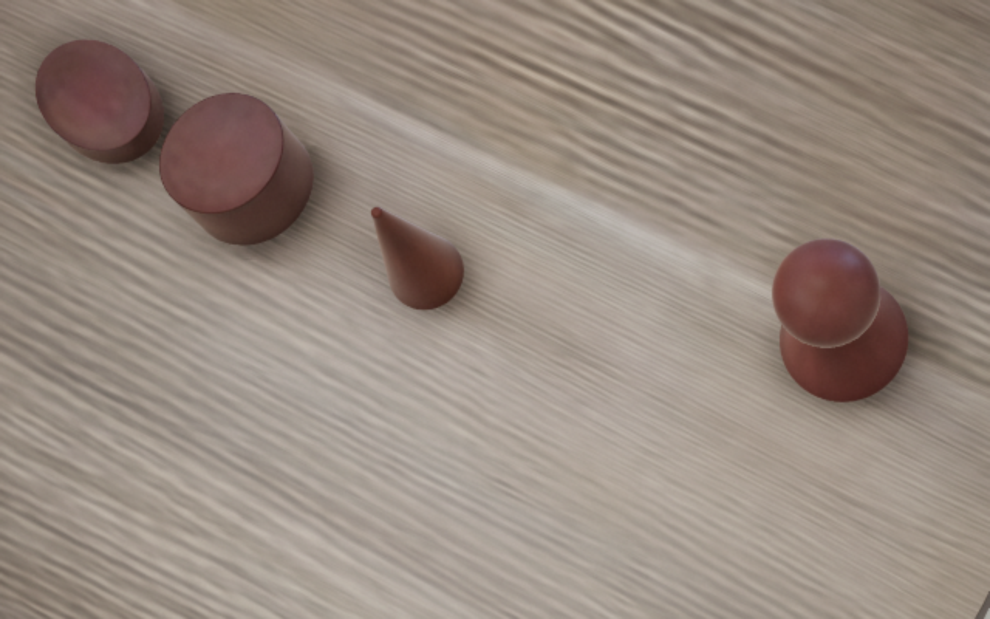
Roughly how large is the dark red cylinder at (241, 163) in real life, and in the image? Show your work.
Actual size ~ 4.0 cm
Edge pixels: (190, 215), (282, 123)
Size in pixels = sqrt((282 - 190)**2 + (215 - 123)**2) = 130 px
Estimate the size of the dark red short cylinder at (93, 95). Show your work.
Actual size ~ 4.4 cm
Edge pixels: (51, 52), (148, 150)
Size in pixels = sqrt((148 - 51)**2 + (150 - 52)**2) = 138 px
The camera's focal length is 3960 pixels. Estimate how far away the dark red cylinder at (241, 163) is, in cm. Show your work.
Distance from the camera = focal length * actual size / size in pixels = 3960 * 4.0 / 130 = 121.8 cm
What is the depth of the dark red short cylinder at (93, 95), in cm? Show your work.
Distance from the camera = focal length * actual size / size in pixels = 3960 * 4.4 / 138 = 126.3 cm
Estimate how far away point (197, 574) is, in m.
1.23
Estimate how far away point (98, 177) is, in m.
1.26
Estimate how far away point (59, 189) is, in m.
1.27
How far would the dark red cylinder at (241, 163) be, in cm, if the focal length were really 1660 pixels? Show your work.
Distance from the camera = focal length * actual size / size in pixels = 1660 * 4.0 / 130 = 51.1 cm
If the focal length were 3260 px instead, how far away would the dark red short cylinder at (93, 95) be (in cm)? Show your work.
Distance from the camera = focal length * actual size / size in pixels = 3260 * 4.4 / 138 = 103.9 cm
